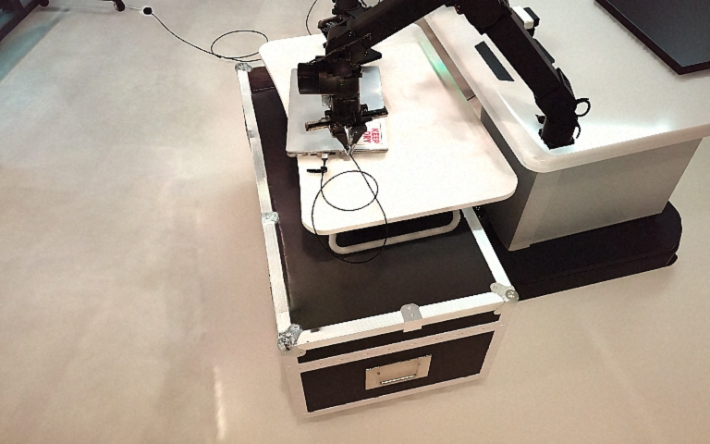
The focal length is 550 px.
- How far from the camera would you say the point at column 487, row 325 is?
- 1.25 metres.
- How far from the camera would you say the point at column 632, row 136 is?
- 1.13 metres.
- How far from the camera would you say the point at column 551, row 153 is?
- 1.11 metres.
